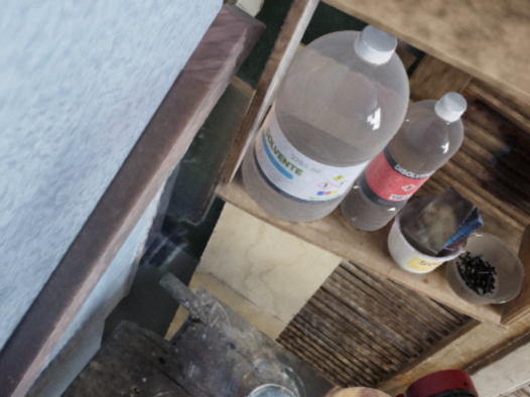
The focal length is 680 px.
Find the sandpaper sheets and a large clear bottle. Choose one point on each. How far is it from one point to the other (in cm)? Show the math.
Sandpaper sheets: pixel (423, 238), depth ~ 93.4 cm
Large clear bottle: pixel (305, 179), depth ~ 87.0 cm
Offset across the image ~ 18.8 cm
Depth offset = 93.4 - 87.0 = 6.4 cm
Distance = sqrt(offset across the image**2 + depth offset**2) = sqrt(18.8**2 + 6.4**2) = 19.9 cm
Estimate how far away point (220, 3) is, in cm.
75.5
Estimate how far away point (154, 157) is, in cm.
81.0
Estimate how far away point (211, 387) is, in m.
1.23
